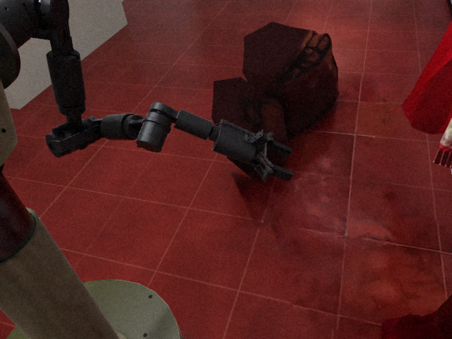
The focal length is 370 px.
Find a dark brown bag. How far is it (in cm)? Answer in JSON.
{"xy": [293, 63], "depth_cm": 216.5}
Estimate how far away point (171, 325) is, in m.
1.177
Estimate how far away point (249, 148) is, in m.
0.872
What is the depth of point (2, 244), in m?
0.653
